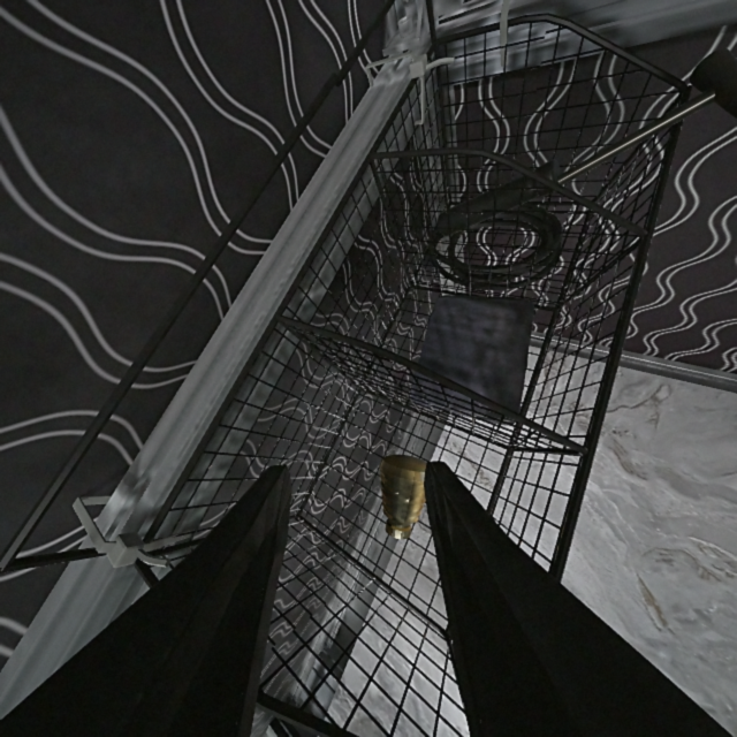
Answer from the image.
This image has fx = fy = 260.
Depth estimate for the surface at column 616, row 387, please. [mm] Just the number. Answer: 393
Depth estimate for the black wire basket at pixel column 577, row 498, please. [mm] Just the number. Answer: 100
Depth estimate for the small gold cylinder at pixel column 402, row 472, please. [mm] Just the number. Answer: 160
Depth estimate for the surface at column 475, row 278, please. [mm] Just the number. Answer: 219
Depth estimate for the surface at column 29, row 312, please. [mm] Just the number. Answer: 87
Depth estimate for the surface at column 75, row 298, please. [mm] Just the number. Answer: 95
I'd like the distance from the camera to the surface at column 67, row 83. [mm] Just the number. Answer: 81
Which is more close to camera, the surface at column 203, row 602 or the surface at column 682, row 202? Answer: surface at column 203, row 602
